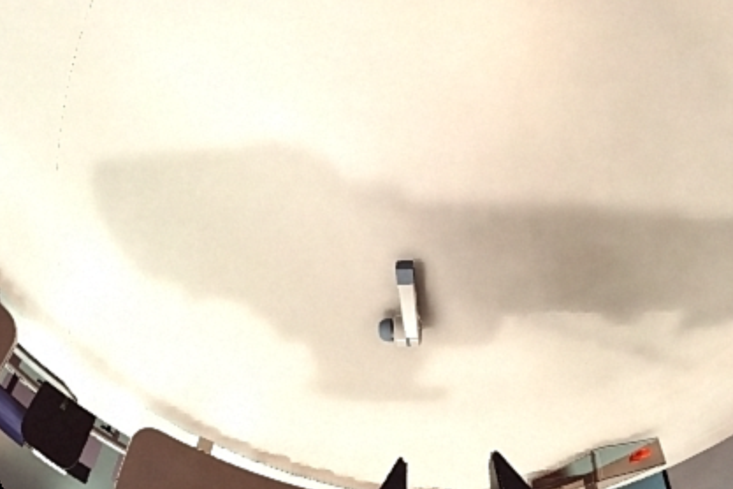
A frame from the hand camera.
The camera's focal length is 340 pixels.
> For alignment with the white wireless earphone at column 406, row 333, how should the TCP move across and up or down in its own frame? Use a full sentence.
You point straight at the white wireless earphone at column 406, row 333 after moving 1.4 cm left and 2.9 cm up.
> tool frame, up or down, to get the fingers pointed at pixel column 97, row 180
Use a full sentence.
In the gripper frame, the vertical direction toward pixel column 97, row 180 is up.
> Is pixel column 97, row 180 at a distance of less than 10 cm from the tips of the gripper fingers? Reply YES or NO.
NO
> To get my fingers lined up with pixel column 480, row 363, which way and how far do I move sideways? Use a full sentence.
I need to move sideways to line up with pixel column 480, row 363, and the move is 2.3 cm right.
